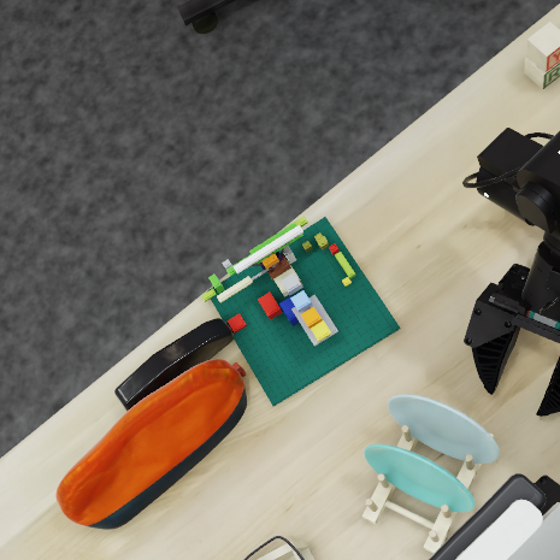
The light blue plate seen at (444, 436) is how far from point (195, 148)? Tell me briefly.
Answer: Point (195, 148) and the light blue plate seen at (444, 436) are 1362mm apart.
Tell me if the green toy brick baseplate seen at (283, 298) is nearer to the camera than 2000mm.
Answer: Yes.
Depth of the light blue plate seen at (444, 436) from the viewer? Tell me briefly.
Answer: In camera coordinates, the light blue plate seen at (444, 436) has a depth of 925mm.
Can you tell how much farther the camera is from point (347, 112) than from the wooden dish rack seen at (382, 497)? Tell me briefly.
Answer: The depth of point (347, 112) exceeds that of the wooden dish rack seen at (382, 497) by 1171mm.
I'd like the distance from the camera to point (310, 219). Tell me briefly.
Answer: The estimated depth of point (310, 219) from the camera is 1081mm.
